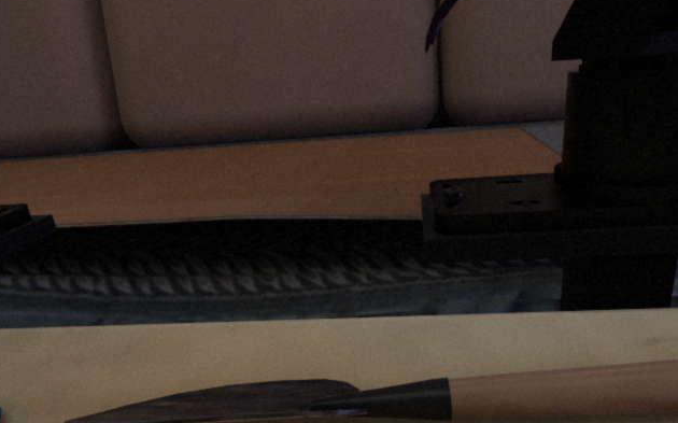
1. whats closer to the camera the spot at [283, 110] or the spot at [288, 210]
spot at [288, 210]
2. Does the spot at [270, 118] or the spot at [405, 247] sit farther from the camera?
spot at [270, 118]
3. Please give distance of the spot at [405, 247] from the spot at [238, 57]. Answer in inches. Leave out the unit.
27.4
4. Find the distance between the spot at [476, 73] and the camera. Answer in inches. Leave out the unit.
35.9
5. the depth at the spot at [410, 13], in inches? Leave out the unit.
36.2
